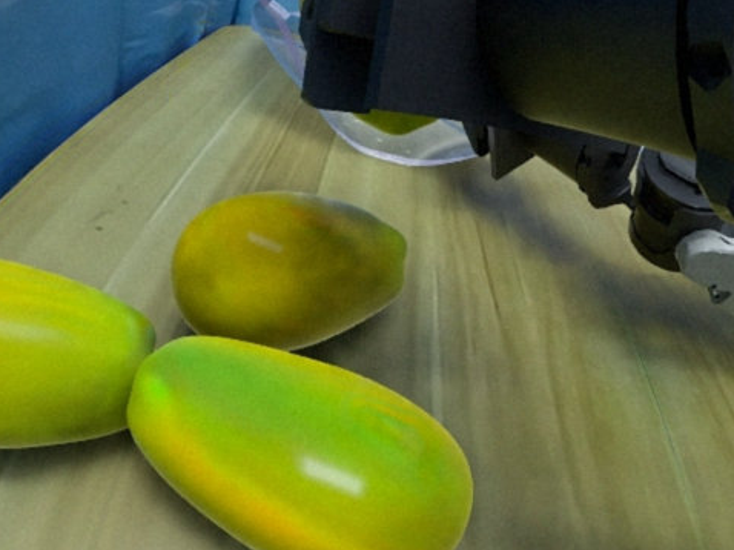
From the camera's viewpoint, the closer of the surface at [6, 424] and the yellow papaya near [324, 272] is the surface at [6, 424].
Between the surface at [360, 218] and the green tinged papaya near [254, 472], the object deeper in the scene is the surface at [360, 218].
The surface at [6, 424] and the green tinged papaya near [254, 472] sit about 3.3 inches from each other.
